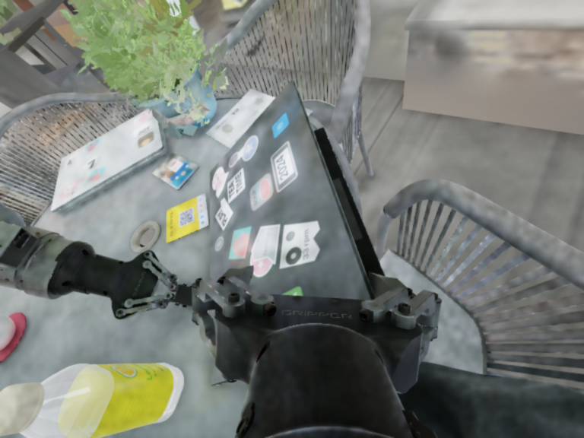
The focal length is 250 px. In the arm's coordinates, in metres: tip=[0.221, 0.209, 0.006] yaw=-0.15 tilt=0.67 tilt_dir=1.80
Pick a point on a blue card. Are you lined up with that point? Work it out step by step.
Blue card: pixel (183, 169)
Going straight down, the gripper lands at: (312, 270)
Gap right in the image ~ -0.329 m
Gap up in the image ~ 0.275 m
Image right, in the arm's axes = (cos(yaw), sin(yaw)) = (cos(-0.15), sin(-0.15)) = (0.989, -0.149)
Image up, in the arm's axes = (-sin(yaw), cos(yaw)) = (0.149, 0.989)
Move = gap right * image right + gap up * image up = -0.329 * (0.989, -0.149) + 0.275 * (0.149, 0.989) = (-0.284, 0.321) m
Target = tip + move = (0.221, 0.209) + (-0.284, 0.321) = (-0.063, 0.530) m
Length of the move = sqrt((-0.284)**2 + 0.321**2) = 0.429 m
Lined up (within 0.02 m)? 0.429 >= 0.02, so no
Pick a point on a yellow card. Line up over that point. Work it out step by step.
Yellow card: pixel (188, 218)
Going straight down, the gripper lands at: (312, 270)
Gap right in the image ~ -0.274 m
Gap up in the image ~ 0.144 m
Image right, in the arm's axes = (cos(yaw), sin(yaw)) = (cos(-0.15), sin(-0.15)) = (0.989, -0.149)
Image up, in the arm's axes = (-sin(yaw), cos(yaw)) = (0.149, 0.989)
Move = gap right * image right + gap up * image up = -0.274 * (0.989, -0.149) + 0.144 * (0.149, 0.989) = (-0.250, 0.183) m
Target = tip + move = (0.221, 0.209) + (-0.250, 0.183) = (-0.029, 0.392) m
Length of the move = sqrt((-0.250)**2 + 0.183**2) = 0.310 m
Already lined up (within 0.02 m)? 0.310 >= 0.02, so no
